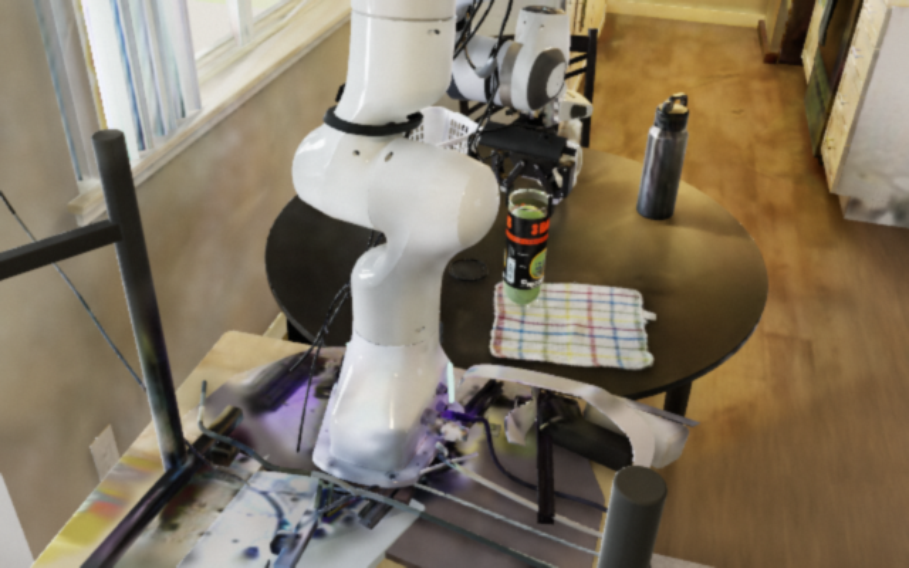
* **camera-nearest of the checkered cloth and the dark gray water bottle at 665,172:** The checkered cloth
